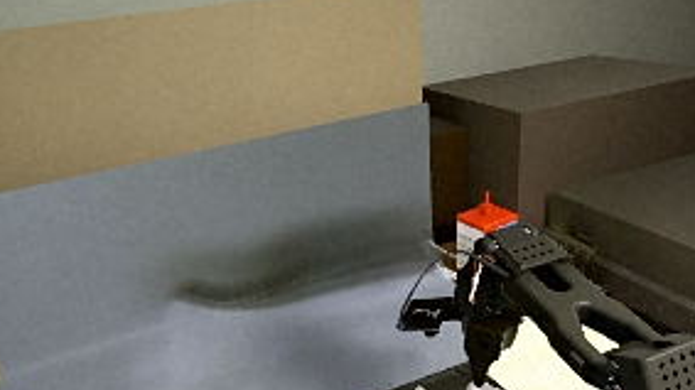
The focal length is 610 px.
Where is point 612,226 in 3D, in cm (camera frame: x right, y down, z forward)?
(37.6, 4.7, 89.2)

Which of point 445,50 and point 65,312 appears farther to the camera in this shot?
point 445,50

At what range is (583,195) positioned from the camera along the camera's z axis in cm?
97.0

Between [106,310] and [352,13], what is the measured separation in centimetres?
55.1

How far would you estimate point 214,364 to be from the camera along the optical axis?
0.812 m

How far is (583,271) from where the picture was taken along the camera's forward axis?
933mm

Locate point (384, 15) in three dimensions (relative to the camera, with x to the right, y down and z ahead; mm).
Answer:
(52, -265, 924)

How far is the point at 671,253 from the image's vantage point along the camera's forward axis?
0.811m

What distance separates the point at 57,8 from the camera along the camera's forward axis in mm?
990

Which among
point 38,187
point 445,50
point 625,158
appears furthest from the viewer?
point 445,50

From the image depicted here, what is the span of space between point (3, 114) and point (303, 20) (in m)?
0.413

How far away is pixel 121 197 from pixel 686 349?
667 mm

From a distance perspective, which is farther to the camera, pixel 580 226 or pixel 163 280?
pixel 580 226

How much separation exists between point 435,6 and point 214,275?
0.756 meters

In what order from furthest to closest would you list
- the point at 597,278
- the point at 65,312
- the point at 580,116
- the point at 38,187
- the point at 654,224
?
the point at 580,116 > the point at 597,278 > the point at 654,224 > the point at 65,312 > the point at 38,187

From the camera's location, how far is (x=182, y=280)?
872 millimetres

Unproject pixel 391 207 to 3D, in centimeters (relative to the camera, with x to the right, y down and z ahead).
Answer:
(7.1, 2.1, 102.1)

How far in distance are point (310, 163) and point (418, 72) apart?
227mm

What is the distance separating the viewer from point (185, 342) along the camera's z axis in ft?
2.787

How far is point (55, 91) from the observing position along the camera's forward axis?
75.3cm

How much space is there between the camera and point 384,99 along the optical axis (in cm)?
96.5

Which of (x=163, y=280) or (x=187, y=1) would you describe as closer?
(x=163, y=280)

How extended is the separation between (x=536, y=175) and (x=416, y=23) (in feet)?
1.004
